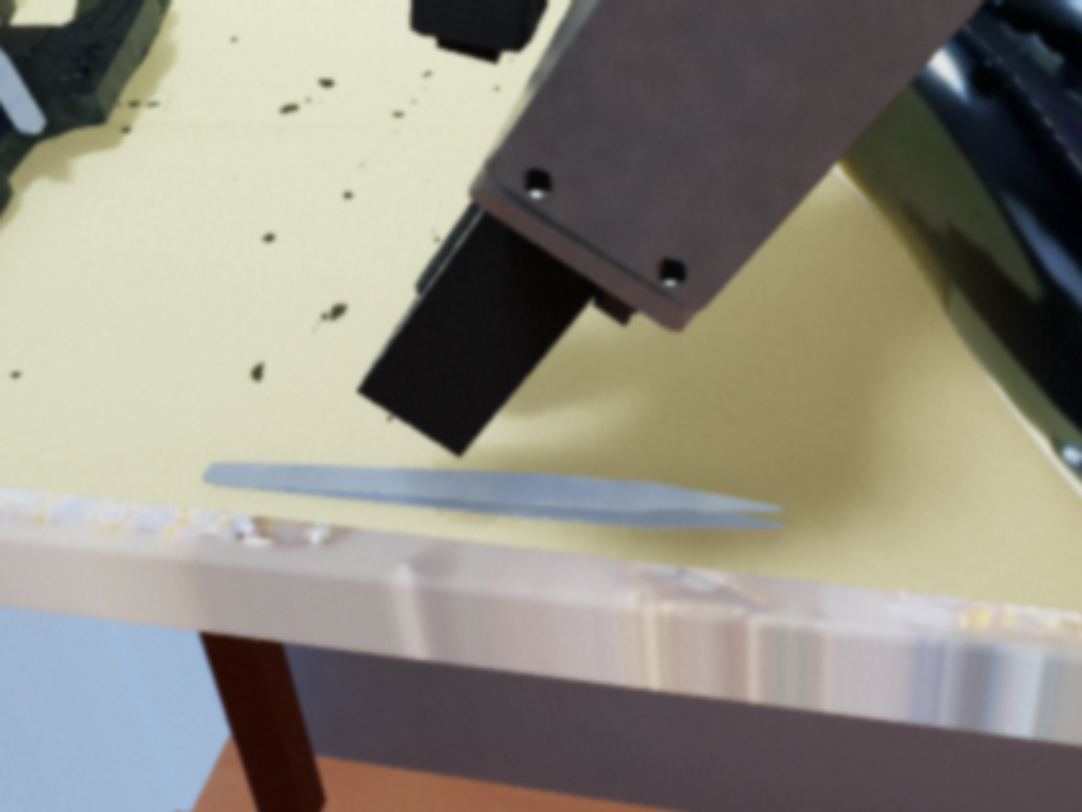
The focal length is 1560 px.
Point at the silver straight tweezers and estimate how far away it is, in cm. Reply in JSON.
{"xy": [528, 499], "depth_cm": 38.9}
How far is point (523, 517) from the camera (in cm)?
39.2
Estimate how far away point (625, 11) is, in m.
0.23
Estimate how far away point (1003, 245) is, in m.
0.41
